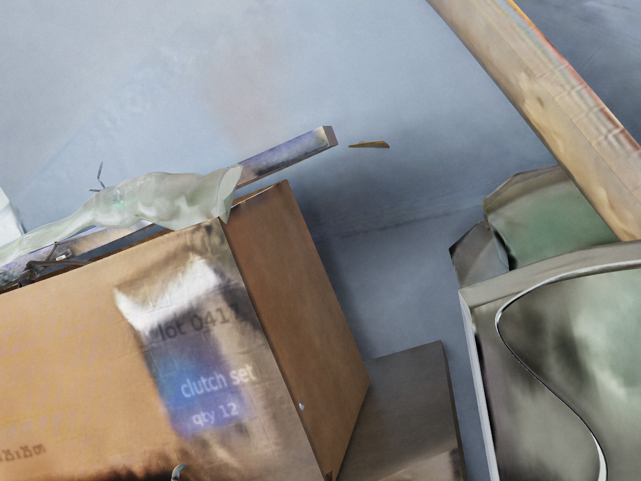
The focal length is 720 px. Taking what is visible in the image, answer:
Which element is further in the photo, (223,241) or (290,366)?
(290,366)

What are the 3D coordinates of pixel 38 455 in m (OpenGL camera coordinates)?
(-0.259, -0.197, -0.665)

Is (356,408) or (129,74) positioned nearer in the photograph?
(356,408)

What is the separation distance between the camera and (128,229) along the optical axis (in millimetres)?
816

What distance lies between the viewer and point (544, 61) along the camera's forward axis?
2.200ft

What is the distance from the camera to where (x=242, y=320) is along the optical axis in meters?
0.598

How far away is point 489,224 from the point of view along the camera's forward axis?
813 millimetres

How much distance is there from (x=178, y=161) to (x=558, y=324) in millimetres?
612

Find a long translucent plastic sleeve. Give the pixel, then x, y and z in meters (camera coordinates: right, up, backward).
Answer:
[169,207], at (-0.147, 0.032, -0.709)

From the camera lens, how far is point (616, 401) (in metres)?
0.453

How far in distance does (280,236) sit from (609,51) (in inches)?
18.09

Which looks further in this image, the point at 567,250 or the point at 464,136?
the point at 464,136

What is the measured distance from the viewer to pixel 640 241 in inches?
18.55

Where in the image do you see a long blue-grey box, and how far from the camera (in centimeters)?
(295, 152), 75.5 centimeters

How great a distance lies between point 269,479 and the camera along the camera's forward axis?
0.624 meters

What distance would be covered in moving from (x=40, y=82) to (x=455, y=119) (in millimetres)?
538

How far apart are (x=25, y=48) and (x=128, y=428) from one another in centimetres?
55.6

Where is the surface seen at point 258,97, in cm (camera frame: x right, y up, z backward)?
(-7.9, 18.0, -91.6)

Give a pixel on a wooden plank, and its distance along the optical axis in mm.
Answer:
[587, 133], 629 mm

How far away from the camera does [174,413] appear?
629 millimetres
